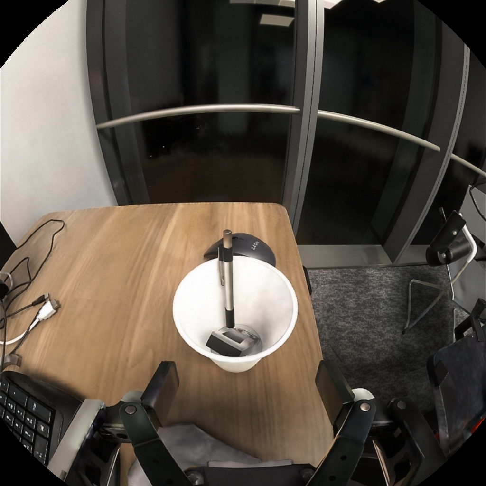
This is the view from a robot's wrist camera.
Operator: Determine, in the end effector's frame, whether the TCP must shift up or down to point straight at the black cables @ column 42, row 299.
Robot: Down.
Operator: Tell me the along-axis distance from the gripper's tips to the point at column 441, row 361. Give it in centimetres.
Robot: 2.5 centimetres.
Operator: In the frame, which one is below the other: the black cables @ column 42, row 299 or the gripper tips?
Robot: The gripper tips.
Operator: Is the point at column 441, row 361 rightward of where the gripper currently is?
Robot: Yes.
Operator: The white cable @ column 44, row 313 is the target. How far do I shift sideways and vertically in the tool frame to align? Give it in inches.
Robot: Left by 12.3 inches, then down by 1.7 inches.
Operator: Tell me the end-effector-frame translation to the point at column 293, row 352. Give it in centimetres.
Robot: Right by 5.5 centimetres, then down by 6.1 centimetres, then forward by 8.4 centimetres.
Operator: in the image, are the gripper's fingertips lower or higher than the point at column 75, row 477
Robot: Higher.
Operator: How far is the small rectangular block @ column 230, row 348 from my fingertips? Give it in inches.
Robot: 1.1 inches.
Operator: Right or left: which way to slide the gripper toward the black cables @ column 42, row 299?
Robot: Left.
